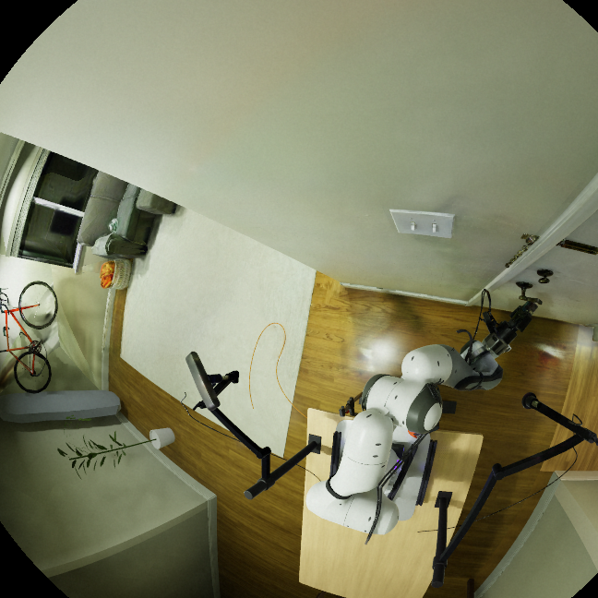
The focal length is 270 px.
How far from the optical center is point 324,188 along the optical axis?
0.45m

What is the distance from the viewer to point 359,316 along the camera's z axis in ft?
6.22

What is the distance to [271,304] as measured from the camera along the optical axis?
2258 millimetres

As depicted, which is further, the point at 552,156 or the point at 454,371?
the point at 454,371

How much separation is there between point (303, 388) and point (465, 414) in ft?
4.09

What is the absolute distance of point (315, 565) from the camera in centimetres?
93.2

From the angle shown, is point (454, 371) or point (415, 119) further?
point (454, 371)

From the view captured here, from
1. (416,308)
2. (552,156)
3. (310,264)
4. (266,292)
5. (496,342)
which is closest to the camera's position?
(552,156)

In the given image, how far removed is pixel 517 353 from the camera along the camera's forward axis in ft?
4.34

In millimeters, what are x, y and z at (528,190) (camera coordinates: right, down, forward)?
(314, -154, 250)

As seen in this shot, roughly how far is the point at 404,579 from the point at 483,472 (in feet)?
3.30

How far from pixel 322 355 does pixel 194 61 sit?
1.96 metres

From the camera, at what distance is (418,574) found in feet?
2.25

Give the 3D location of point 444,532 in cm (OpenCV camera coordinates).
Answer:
(45.3, 76.3, 53.6)

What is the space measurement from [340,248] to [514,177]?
0.64m

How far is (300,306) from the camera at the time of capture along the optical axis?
6.973 ft

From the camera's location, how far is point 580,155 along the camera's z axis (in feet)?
0.46
